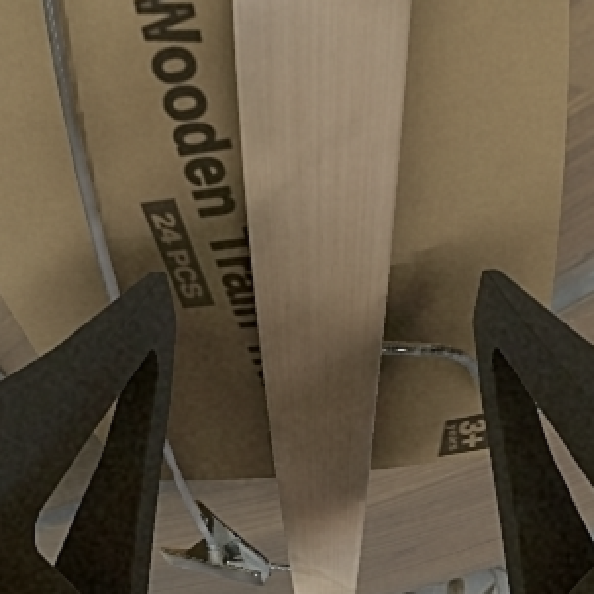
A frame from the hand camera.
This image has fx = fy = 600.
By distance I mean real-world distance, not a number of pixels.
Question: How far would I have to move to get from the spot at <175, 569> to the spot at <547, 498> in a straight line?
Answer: About 42.3 centimetres.

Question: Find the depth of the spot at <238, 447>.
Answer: About 19.0 centimetres.

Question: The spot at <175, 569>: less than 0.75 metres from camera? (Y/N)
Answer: Y.

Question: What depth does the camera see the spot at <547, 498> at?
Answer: About 9.1 centimetres.

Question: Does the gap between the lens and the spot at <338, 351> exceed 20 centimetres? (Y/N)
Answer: N.

